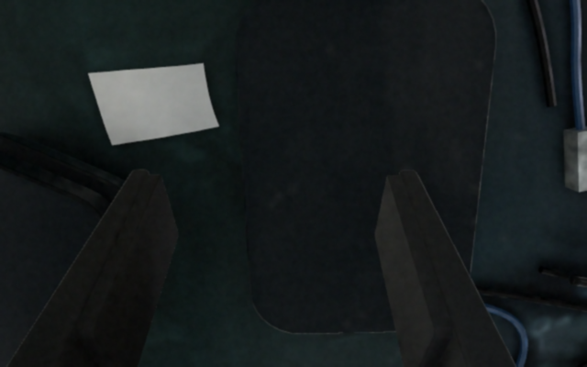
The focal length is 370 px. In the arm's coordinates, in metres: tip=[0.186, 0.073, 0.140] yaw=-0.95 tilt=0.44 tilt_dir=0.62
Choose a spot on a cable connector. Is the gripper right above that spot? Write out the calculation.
Cable connector: pixel (575, 144)
Where the gripper would land: (283, 154)
Error right in the image ≈ 0.168 m
Error up in the image ≈ -0.003 m
Image right, in the arm's axes = (cos(yaw), sin(yaw)) = (cos(-0.95), sin(-0.95)) = (0.582, -0.813)
Image up, in the arm's axes = (-sin(yaw), cos(yaw)) = (0.813, 0.582)
Move = error right × image right + error up × image up = 0.168 × (0.582, -0.813) + (-0.003) × (0.813, 0.582) = (0.095, -0.138) m
New position = tip + move = (0.186, 0.073) + (0.095, -0.138) = (0.281, -0.065) m
Distance to move = √(0.095² + (-0.138)²) = 0.168 m
Lined up (within 0.02 m)? 0.168 ≥ 0.02, so no
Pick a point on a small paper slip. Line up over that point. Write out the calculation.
Small paper slip: pixel (141, 95)
Where the gripper would land: (283, 154)
Error right in the image ≈ -0.083 m
Error up in the image ≈ 0.024 m
Image right, in the arm's axes = (cos(yaw), sin(yaw)) = (cos(-0.95), sin(-0.95)) = (0.582, -0.813)
Image up, in the arm's axes = (-sin(yaw), cos(yaw)) = (0.813, 0.582)
Move = error right × image right + error up × image up = -0.083 × (0.582, -0.813) + 0.024 × (0.813, 0.582) = (-0.029, 0.081) m
New position = tip + move = (0.186, 0.073) + (-0.029, 0.081) = (0.157, 0.154) m
Distance to move = √((-0.029)² + 0.081²) = 0.086 m
Lined up before moving (within 0.02 m)? 0.086 ≥ 0.02, so no
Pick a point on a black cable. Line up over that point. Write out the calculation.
Black cable: pixel (535, 10)
Where the gripper would land: (283, 154)
Error right in the image ≈ 0.135 m
Error up in the image ≈ 0.068 m
Image right, in the arm's axes = (cos(yaw), sin(yaw)) = (cos(-0.95), sin(-0.95)) = (0.582, -0.813)
Image up, in the arm's axes = (-sin(yaw), cos(yaw)) = (0.813, 0.582)
Move = error right × image right + error up × image up = 0.135 × (0.582, -0.813) + 0.068 × (0.813, 0.582) = (0.134, -0.070) m
New position = tip + move = (0.186, 0.073) + (0.134, -0.070) = (0.320, 0.003) m
Distance to move = √(0.134² + (-0.070)²) = 0.151 m
Lined up before moving (within 0.02 m)? 0.151 ≥ 0.02, so no
